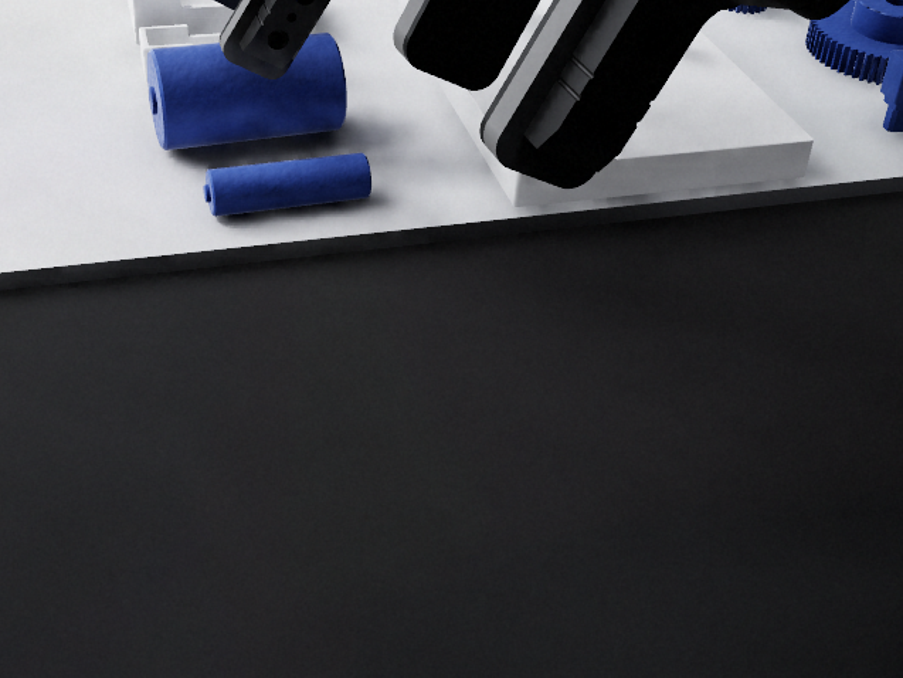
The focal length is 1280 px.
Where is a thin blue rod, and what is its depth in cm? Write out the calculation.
Location: (346, 180)
Endpoints: (204, 193), (371, 175)
Apparent size = sqrt((371 - 204)**2 + (193 - 175)**2) = 168 px
Real size ~ 5.1 cm
Distance = focal length * real size / apparent size = 1280 * 5.1 / 168 = 38.9 cm
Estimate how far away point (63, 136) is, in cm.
42.5
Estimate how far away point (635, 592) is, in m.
0.28
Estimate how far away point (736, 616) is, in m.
0.28
